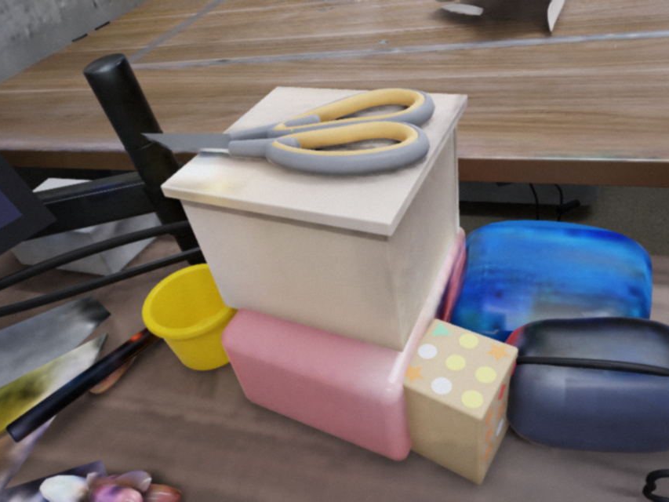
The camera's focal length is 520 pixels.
What is the Euclidean distance between the beige dotted box near (452,422) and the scissors near (296,135), in centimeters?
Answer: About 18.6 centimetres.
What is the Euclidean distance between the slate glasses case near (637,372) and the black pen near (71,393), in centimeters?
Answer: About 38.4 centimetres.
What is the Euclidean distance between the pink container near (334,400) and the surface at (250,440), in centimeters?
Answer: About 8.9 centimetres.
What is the Euclidean distance between the surface at (141,362) and the surface at (554,197), in centimeters?
Answer: About 149.5 centimetres.
What is the Euclidean distance between the surface at (176,201) and the surface at (316,426), in centimeters?
Answer: About 24.7 centimetres.
What is the Euclidean distance between the surface at (133,7) and the surface at (420,125), in centimeters?
Answer: About 109.0 centimetres.
